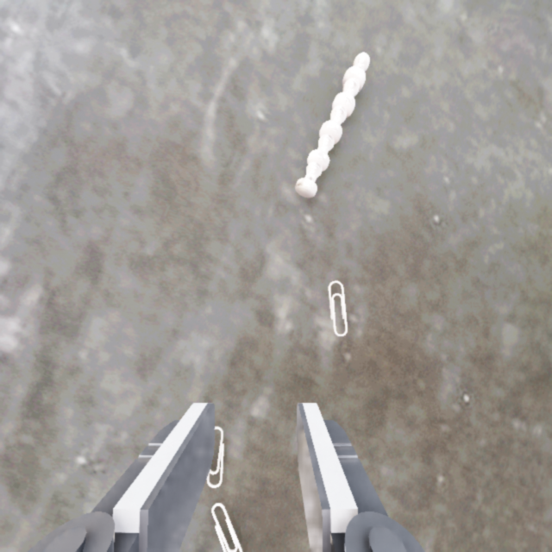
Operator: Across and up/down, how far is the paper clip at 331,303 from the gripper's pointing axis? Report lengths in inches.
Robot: 1.4 inches to the right, 1.7 inches up
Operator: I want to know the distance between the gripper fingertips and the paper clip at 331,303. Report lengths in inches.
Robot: 2.6 inches
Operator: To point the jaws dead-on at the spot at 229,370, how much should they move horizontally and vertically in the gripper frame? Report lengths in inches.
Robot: 0.7 inches to the left, 0.3 inches up
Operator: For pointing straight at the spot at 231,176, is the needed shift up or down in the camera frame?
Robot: up
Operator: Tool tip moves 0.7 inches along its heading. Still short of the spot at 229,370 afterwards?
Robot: yep
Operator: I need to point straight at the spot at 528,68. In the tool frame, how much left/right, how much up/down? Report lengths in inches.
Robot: 6.1 inches to the right, 7.1 inches up
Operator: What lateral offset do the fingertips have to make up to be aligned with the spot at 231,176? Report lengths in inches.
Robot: 0.7 inches to the left
